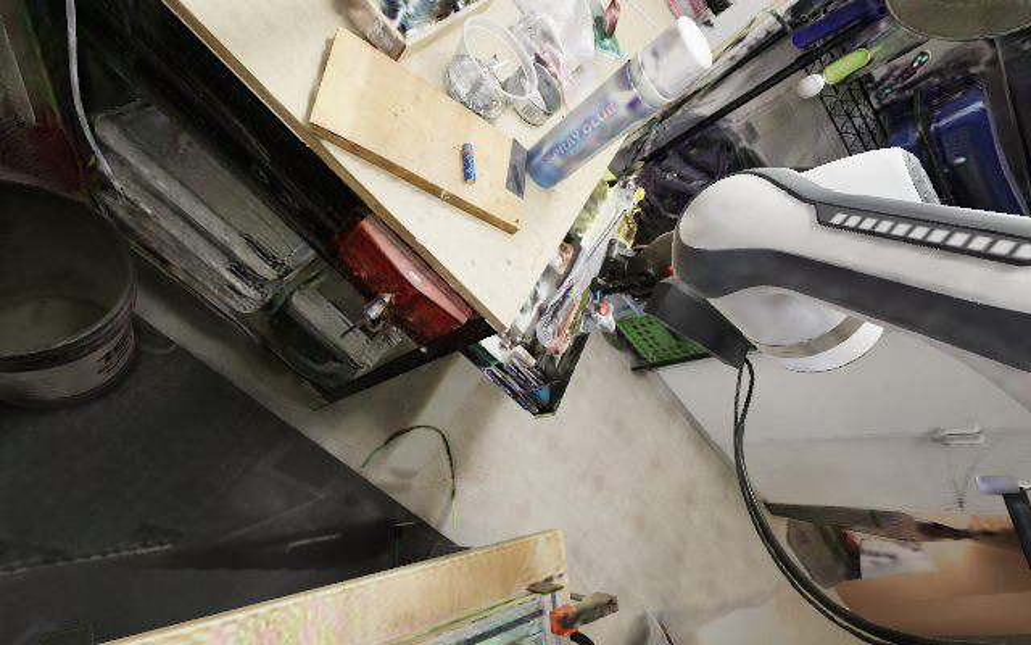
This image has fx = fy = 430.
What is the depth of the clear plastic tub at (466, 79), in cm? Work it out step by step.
Actual size ~ 11.1 cm
Opposite edges: (456, 48), (531, 96)
Size in pixels = sqrt((531 - 456)**2 + (96 - 48)**2) = 89 px
Distance from the camera = focal length * actual size / size in pixels = 430 * 11.1 / 89 = 53.6 cm
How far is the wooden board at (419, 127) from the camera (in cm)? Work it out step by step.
Actual size ~ 26.2 cm
Opposite edges: (322, 77), (525, 182)
Size in pixels = sqrt((525 - 322)**2 + (182 - 77)**2) = 229 px
Distance from the camera = focal length * actual size / size in pixels = 430 * 26.2 / 229 = 49.2 cm
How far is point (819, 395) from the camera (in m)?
1.806
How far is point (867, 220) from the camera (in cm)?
22.5
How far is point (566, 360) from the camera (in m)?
0.853
